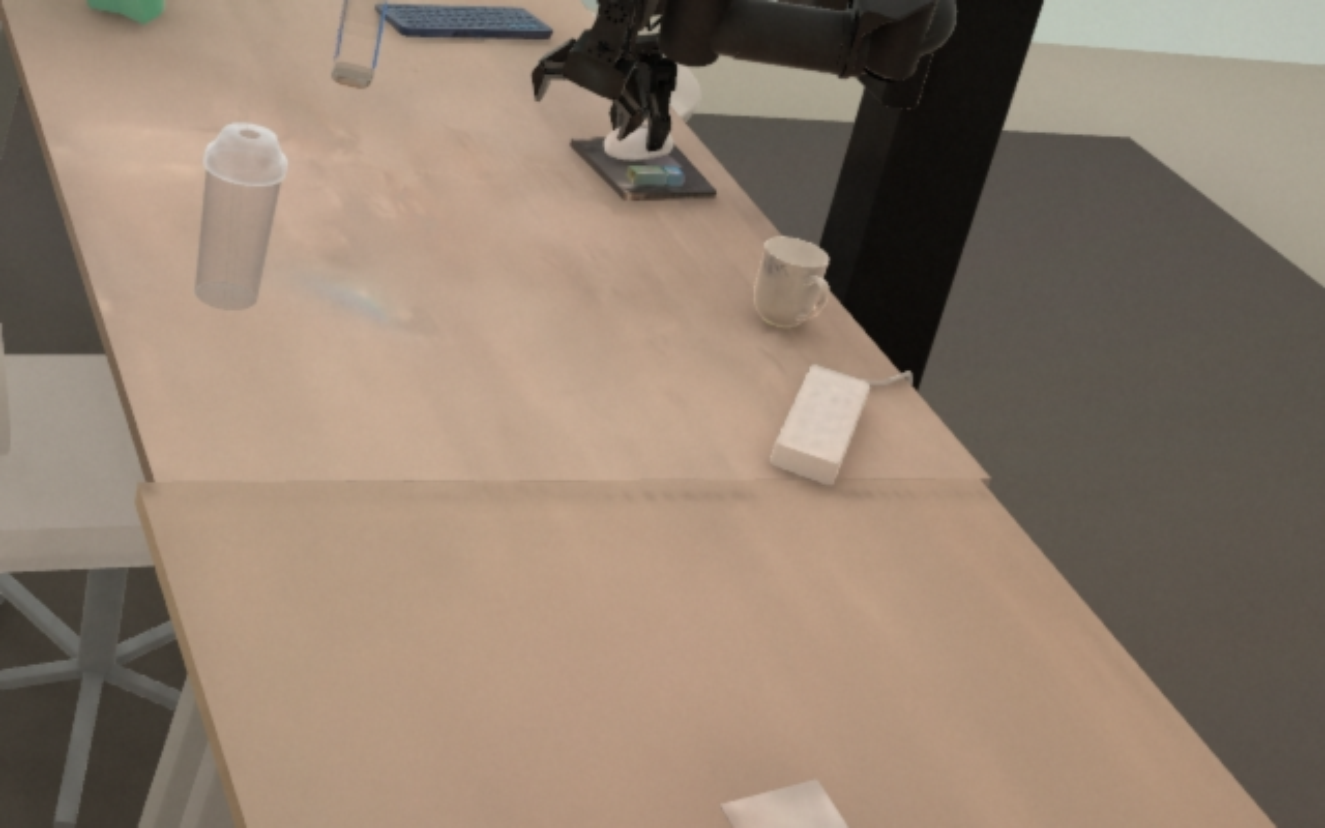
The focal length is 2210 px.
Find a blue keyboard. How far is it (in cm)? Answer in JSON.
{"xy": [413, 25], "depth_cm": 350.5}
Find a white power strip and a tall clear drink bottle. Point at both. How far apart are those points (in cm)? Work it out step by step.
White power strip: at (814, 456), depth ≈ 253.1 cm
Tall clear drink bottle: at (222, 278), depth ≈ 255.4 cm
Gap in the image plane ≈ 71.2 cm
Depth gap = 255.4 - 253.1 = 2.3 cm
Straight-line distance = sqrt(gap in the image plane^2 + depth gap^2) = sqrt(71.2^2 + 2.3^2) = 71.2 cm
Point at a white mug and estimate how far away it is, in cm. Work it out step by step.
Location: (779, 276)
Edges: (789, 326), (793, 238)
Size in pixels = sqrt((793 - 789)^2 + (326 - 238)^2) = 88 px
True size ≈ 12.1 cm
Depth = focal length * true size / size in pixels = 2210 * 12.1 / 88 = 303.9 cm
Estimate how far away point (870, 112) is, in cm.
337.1
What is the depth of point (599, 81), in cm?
272.2
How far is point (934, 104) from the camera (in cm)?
328.3
